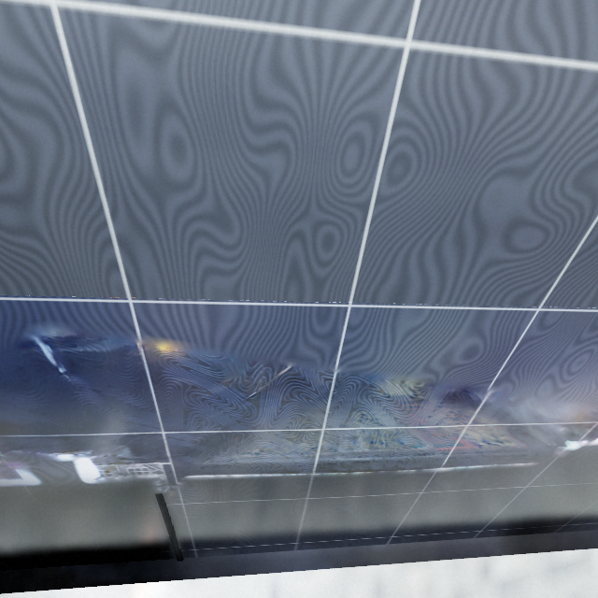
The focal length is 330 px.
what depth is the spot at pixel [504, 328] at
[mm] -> 790
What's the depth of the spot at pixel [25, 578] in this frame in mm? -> 1382
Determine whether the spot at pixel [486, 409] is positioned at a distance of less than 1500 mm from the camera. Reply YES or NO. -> YES
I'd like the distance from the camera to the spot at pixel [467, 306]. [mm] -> 741
